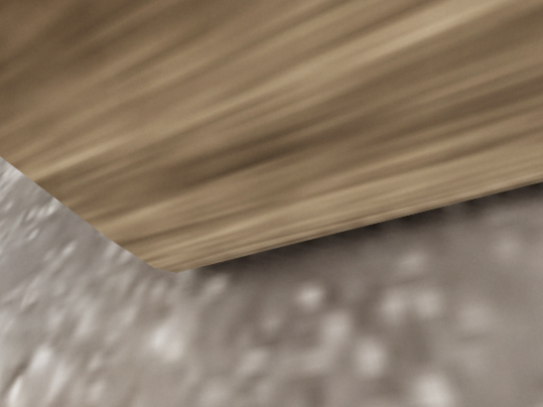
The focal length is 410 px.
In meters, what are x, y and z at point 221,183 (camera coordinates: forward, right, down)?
(0.059, -0.007, -0.003)

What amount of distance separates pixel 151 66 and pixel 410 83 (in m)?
0.029

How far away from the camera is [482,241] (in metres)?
0.066

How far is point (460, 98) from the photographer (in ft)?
0.156

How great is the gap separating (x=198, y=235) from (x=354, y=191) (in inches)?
1.08

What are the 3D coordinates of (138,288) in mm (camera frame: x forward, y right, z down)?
(94, -31, 20)

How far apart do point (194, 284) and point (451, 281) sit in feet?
0.165

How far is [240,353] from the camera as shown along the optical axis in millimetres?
72

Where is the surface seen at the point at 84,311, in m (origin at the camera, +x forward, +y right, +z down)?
(0.098, -0.046, 0.027)

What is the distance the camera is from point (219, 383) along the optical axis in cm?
7.0

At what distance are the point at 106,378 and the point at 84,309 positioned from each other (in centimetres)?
2.3

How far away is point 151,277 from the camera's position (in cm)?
9.5

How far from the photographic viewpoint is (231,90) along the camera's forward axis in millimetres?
47

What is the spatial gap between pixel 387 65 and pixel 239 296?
52mm

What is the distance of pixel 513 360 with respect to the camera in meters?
0.054

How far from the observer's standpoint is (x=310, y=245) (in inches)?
3.15

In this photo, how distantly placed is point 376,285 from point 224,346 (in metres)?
0.030

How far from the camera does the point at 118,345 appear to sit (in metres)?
0.086
